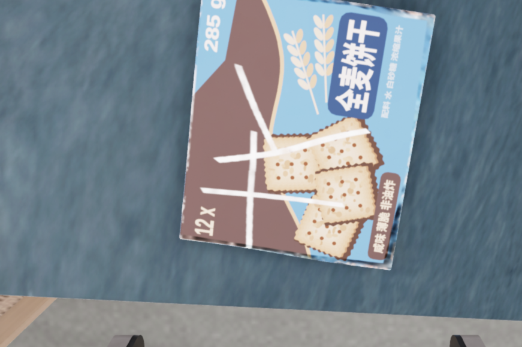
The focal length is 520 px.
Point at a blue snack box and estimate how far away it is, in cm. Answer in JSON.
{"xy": [258, 153], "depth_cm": 33.1}
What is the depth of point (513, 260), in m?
0.40
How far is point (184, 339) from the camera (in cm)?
121.9
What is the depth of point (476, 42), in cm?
36.5
